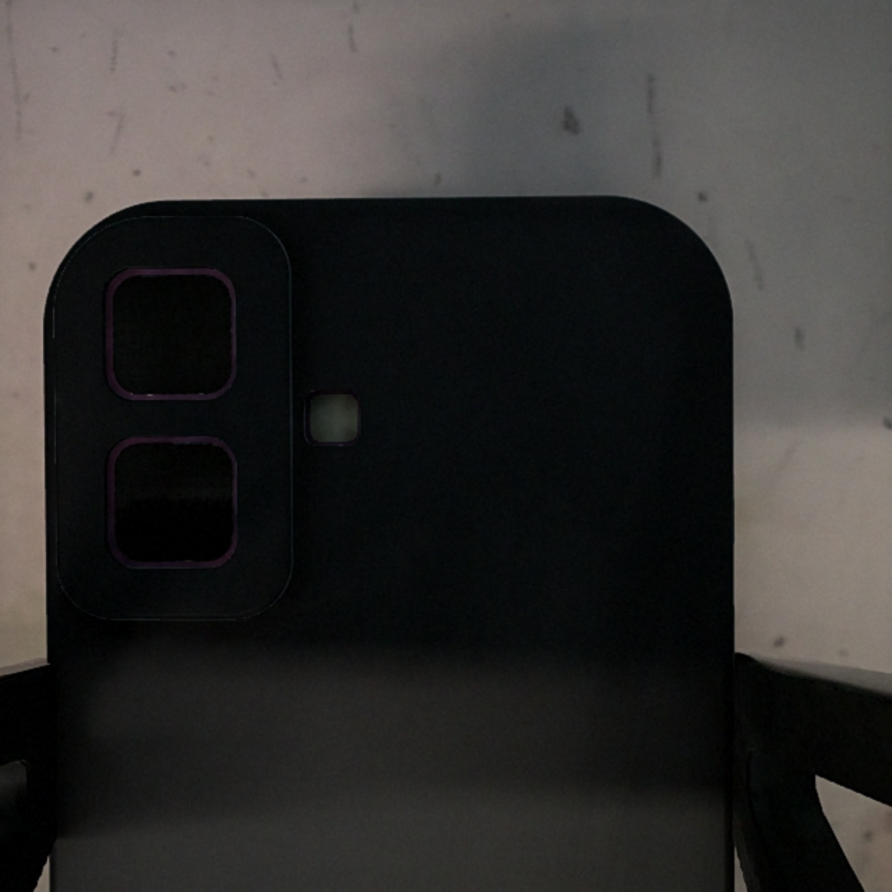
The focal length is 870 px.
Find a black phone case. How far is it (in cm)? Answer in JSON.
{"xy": [428, 611], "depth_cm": 9.2}
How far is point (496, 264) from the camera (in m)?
0.09
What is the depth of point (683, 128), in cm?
15.7
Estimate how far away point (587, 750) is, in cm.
9.2
